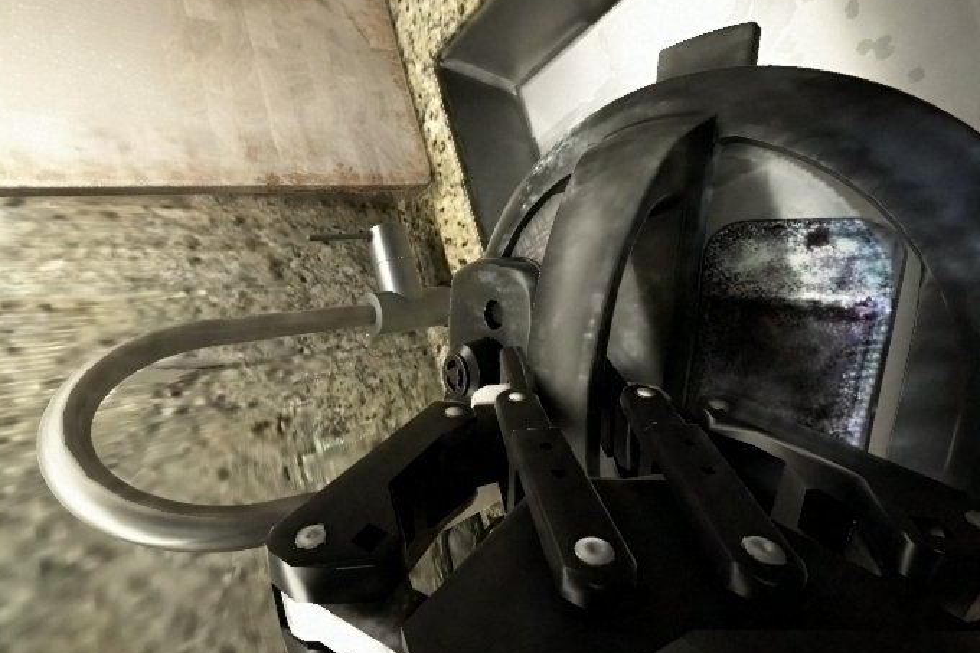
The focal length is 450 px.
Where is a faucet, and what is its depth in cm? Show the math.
Location: (399, 287)
Edges: (400, 256), (410, 329)
Size in the image = √((410 − 400)² + (329 − 256)²) = 74 px
Real size ≈ 7.8 cm
Depth = focal length × real size ÷ size in the image = 450 × 7.8 ÷ 74 = 47.4 cm
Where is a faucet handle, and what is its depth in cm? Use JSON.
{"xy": [395, 247], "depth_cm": 47.6}
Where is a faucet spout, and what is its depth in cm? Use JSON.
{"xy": [59, 444], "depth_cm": 23.2}
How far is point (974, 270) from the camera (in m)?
0.11
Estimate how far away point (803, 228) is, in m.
0.14
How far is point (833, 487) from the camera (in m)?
0.10
